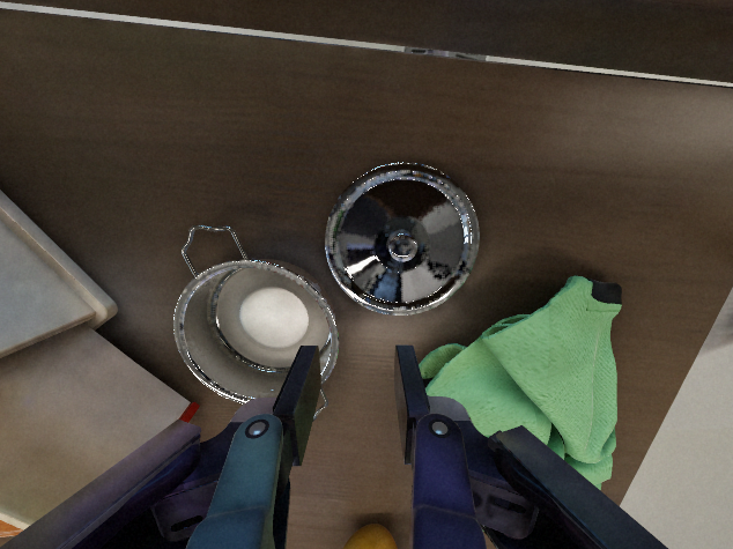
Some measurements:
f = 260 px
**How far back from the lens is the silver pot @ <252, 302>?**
18.2 cm.

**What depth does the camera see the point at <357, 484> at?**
23.1 cm.

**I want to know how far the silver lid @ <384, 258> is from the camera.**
16.7 cm.

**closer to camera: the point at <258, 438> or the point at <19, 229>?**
The point at <258, 438>.

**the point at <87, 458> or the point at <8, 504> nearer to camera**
The point at <8, 504>.

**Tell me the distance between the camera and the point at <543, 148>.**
15.0 cm.

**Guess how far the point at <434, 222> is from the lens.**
16.1 cm.

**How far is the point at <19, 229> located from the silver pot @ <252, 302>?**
14.4 cm.

